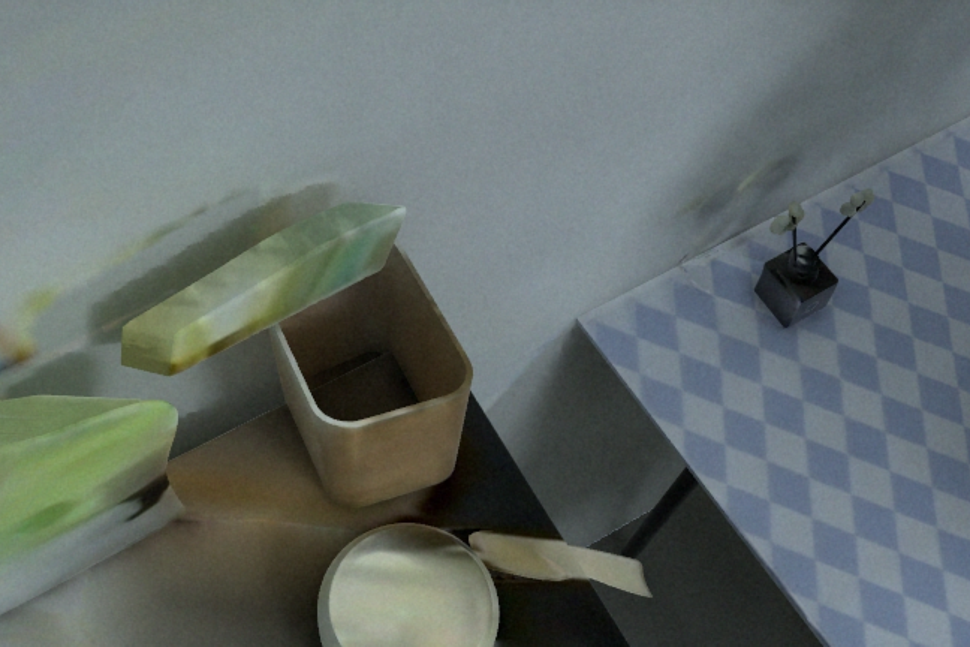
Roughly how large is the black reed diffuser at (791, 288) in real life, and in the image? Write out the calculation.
Physical size: about 5.7 cm
Edges: (768, 307), (823, 262)
Apparent size = sqrt((823 - 768)^2 + (307 - 262)^2) = 71 px
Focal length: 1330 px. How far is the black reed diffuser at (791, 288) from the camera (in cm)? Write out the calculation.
Distance from the camera = focal length * physical size / apparent size = 1330 * 5.7 / 71 = 106.8 cm
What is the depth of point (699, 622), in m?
1.719
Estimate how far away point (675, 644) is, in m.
1.703
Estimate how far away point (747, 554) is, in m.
1.767
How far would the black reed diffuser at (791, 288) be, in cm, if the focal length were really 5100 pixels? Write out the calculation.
Distance from the camera = focal length * physical size / apparent size = 5100 * 5.7 / 71 = 409.4 cm
